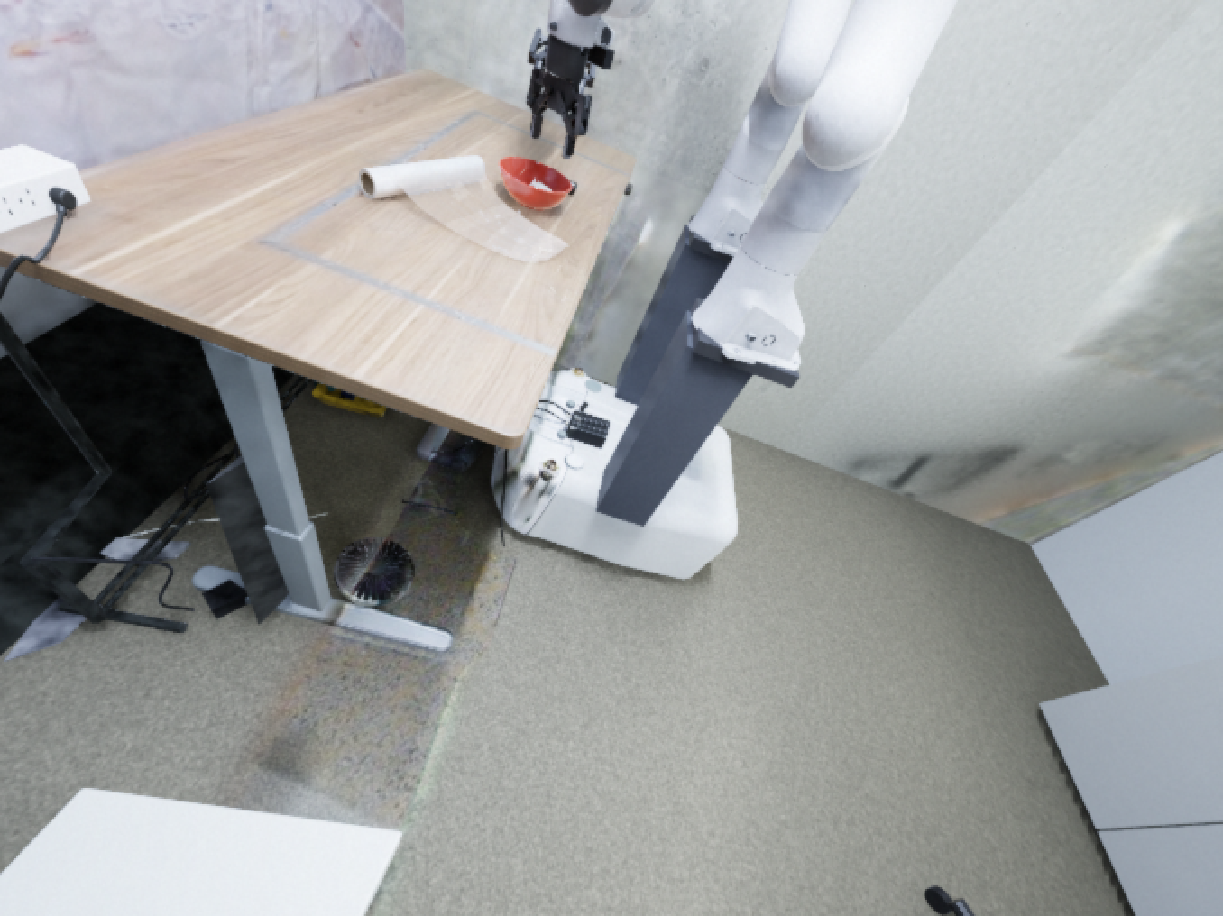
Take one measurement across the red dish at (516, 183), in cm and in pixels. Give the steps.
True size ≈ 14.7 cm
Edges: (499, 167), (564, 200)
Size in pixels = √((564 − 499)² + (200 − 167)²) = 73 px
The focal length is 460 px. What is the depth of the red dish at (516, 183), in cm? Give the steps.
Distance = focal length × true size ÷ size in pixels = 460 × 14.7 ÷ 73 = 92.6 cm
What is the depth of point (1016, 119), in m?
1.295
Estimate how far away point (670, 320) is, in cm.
133.1
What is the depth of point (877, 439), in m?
2.136
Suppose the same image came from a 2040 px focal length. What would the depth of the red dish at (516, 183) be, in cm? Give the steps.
Distance = focal length × true size ÷ size in pixels = 2040 × 14.7 ÷ 73 = 410.8 cm
